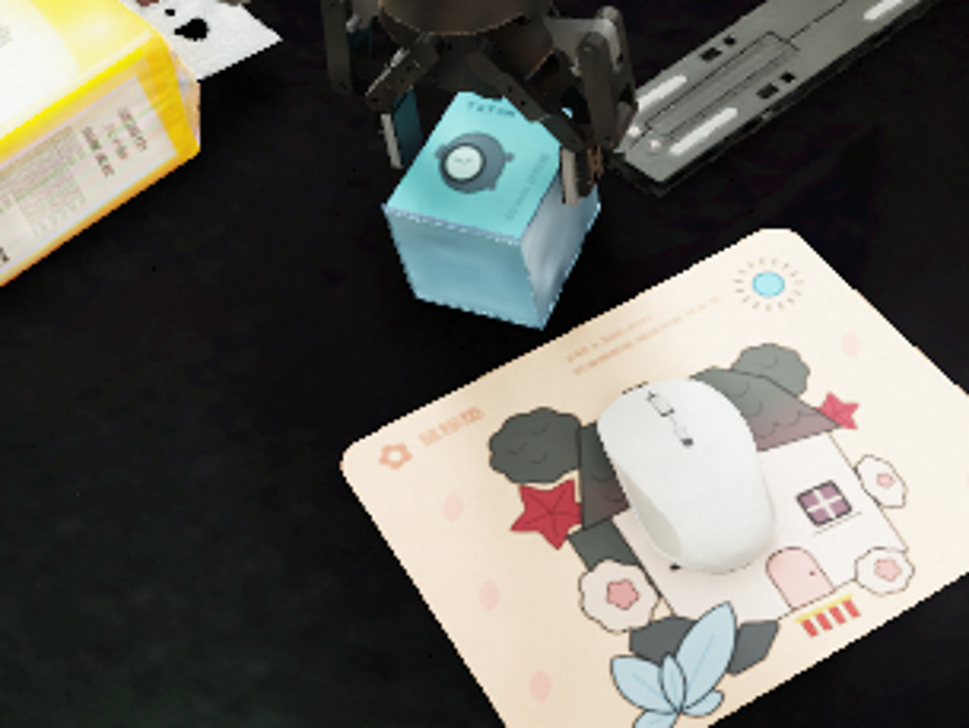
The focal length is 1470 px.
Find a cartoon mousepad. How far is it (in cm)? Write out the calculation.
Location: (894, 484)
Endpoints: (448, 635), (920, 356)
Size in the image = √((920 − 448)² + (635 − 356)²) = 548 px
Actual size ≈ 25.8 cm
Distance from the camera = focal length × actual size ÷ size in the image = 1470 × 25.8 ÷ 548 = 69.2 cm
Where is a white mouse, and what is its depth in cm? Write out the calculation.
Location: (675, 472)
Endpoints: (629, 505), (755, 450)
Size in the image = √((755 − 629)² + (505 − 450)²) = 137 px
Actual size ≈ 6.0 cm
Distance from the camera = focal length × actual size ÷ size in the image = 1470 × 6.0 ÷ 137 = 64.4 cm
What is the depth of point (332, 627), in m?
0.65
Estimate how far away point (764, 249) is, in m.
0.74
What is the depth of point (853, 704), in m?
0.59
